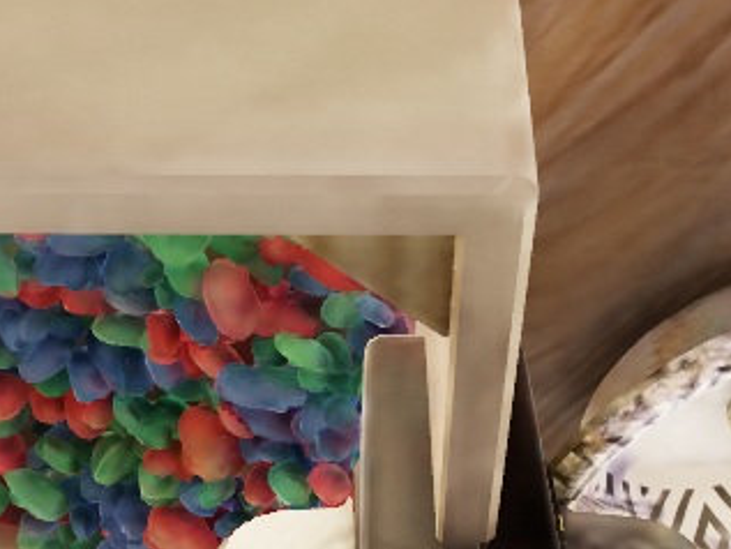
[INFO] farther target (the point at (111,252), the point at (626,365)): point at (626,365)
[INFO] closer one (the point at (690,328), the point at (222,277)): point at (222,277)
[INFO] range to the point at (469,289) (mm): 90
